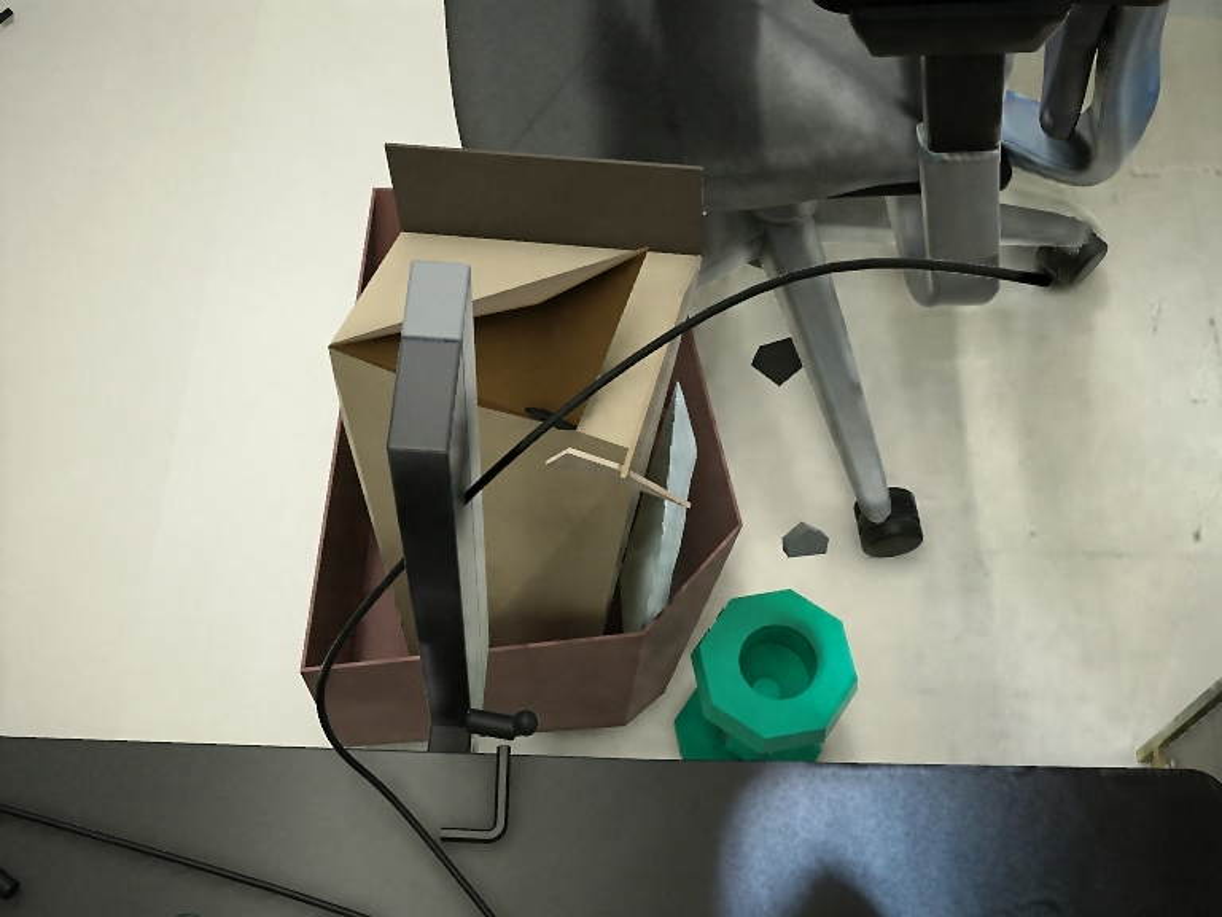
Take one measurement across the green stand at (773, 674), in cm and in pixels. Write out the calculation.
True span: about 13.2 cm
Edge pixels: (693, 673), (857, 676)
Span in pixels = sqrt((857 - 693)^2 + (676 - 673)^2) = 164 px
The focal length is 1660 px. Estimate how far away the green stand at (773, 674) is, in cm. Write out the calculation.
Distance = focal length * true span / span in pixels = 1660 * 13.2 / 164 = 133.6 cm
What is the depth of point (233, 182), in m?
1.780
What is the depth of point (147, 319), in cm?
170.0
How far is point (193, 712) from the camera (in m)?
1.518
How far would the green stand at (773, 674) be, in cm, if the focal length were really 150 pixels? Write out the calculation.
Distance = focal length * true span / span in pixels = 150 * 13.2 / 164 = 12.1 cm
